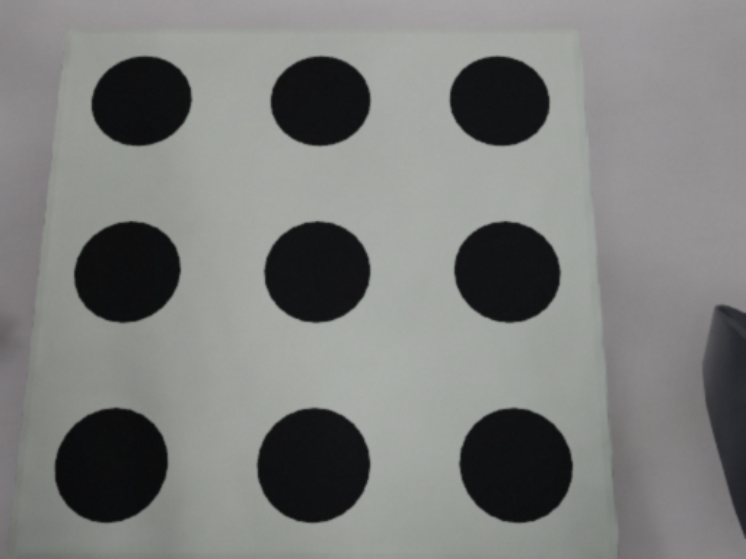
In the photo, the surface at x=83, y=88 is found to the left of the gripper.
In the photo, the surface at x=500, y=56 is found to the right of the gripper.
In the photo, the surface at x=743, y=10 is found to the right of the gripper.
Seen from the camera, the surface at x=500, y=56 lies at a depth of 4 inches.
